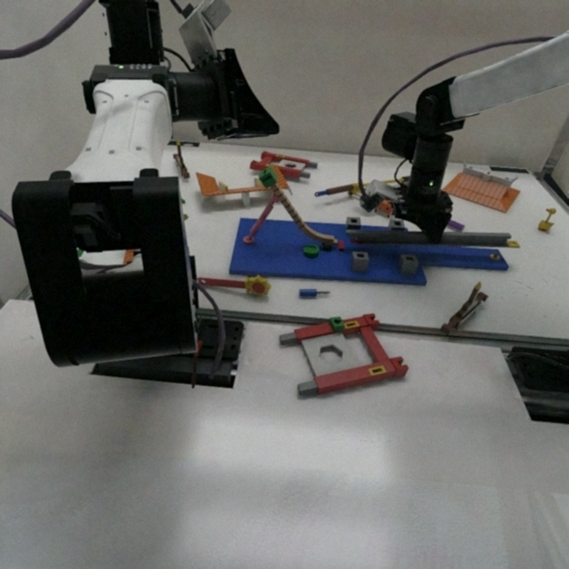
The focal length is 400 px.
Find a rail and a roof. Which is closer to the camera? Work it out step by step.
Rail: at (366, 236), depth: about 79.0 cm
Roof: at (486, 191), depth: about 101.7 cm
Compare the depths: 79.0 < 101.7
Closer to the camera: rail
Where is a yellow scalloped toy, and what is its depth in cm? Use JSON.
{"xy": [259, 288], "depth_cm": 69.2}
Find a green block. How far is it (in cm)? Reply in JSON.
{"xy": [267, 178], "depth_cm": 71.1}
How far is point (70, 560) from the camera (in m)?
0.393
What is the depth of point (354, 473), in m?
0.472
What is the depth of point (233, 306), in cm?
68.5
